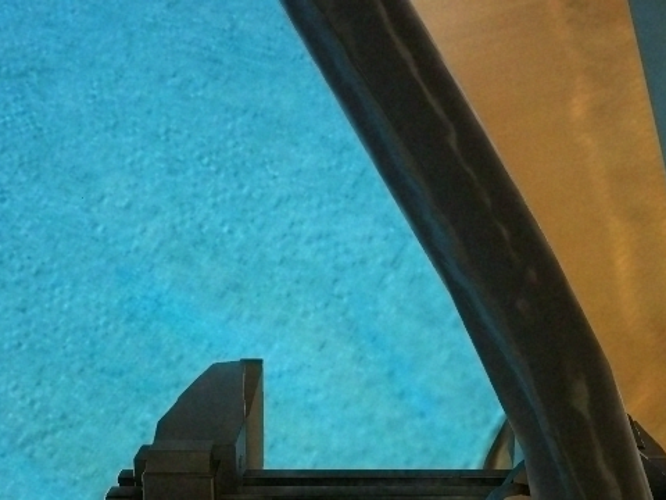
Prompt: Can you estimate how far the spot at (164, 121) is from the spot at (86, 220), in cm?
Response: approximately 4.6 centimetres

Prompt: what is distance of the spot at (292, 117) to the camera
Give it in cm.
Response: approximately 29.4 centimetres

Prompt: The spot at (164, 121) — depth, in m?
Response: approximately 0.285 metres

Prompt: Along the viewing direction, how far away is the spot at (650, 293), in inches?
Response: approximately 13.0 inches

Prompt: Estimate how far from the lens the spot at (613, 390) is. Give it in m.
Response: approximately 0.044 metres

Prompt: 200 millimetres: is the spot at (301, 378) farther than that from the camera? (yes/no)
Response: yes

